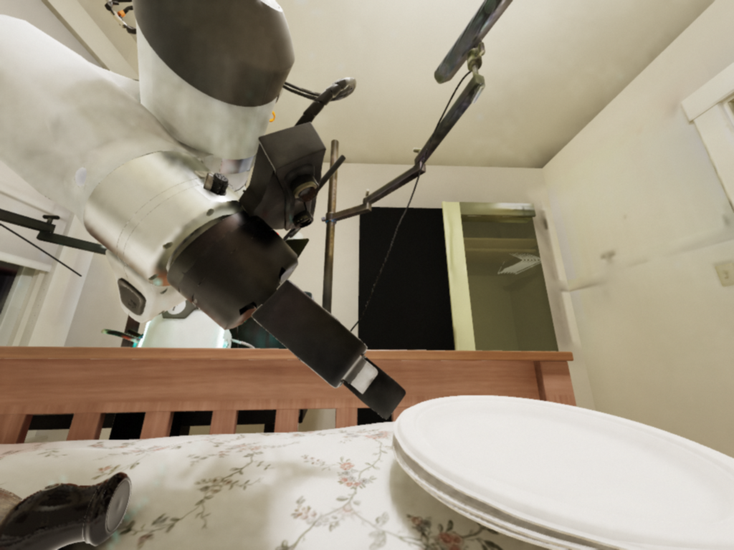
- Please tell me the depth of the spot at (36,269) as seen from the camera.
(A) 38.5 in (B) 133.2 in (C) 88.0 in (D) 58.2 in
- A
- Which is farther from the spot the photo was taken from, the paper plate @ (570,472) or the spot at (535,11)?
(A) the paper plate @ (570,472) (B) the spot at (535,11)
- B
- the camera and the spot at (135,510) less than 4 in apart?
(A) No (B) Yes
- A
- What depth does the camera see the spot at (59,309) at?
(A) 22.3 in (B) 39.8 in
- B
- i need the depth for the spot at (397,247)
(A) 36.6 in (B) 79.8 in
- B
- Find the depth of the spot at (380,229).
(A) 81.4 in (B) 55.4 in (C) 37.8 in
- A
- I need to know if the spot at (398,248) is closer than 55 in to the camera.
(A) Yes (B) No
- B
